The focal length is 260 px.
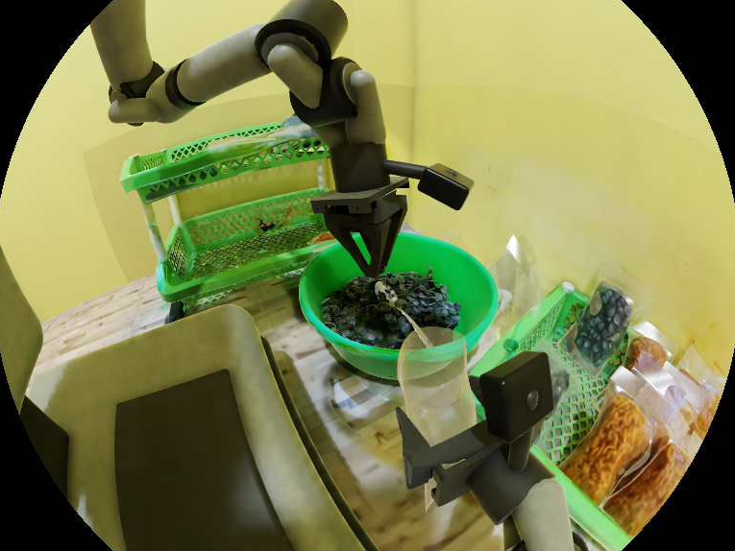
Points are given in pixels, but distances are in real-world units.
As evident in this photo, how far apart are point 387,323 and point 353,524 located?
1.088 feet

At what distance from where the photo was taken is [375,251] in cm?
26.1

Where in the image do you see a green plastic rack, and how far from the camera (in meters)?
(231, 280), 0.501 meters

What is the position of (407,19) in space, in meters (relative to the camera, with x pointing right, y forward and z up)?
(0.123, 0.502, 0.778)

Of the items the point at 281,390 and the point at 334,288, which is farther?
the point at 334,288

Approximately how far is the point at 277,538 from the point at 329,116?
12.37 inches

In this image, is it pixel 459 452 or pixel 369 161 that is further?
pixel 369 161

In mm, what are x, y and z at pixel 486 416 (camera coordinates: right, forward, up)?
(69, 123, -81)

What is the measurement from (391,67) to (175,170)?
2.080 ft

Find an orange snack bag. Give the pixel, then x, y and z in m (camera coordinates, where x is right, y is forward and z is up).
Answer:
(627, 408), at (0.364, 0.192, -0.186)

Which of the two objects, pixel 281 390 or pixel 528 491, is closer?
pixel 528 491

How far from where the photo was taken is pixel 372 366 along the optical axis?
1.193ft

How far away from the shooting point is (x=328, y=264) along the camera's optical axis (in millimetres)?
508

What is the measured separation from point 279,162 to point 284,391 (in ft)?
1.383

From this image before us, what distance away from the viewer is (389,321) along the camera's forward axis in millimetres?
452

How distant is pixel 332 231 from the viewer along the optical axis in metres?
0.264

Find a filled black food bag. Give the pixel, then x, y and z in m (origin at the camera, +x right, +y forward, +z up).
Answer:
[616, 286], at (0.496, 0.345, -0.022)

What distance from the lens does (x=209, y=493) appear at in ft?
0.373

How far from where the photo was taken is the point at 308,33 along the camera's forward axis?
0.119 m

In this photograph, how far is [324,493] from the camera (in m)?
0.151
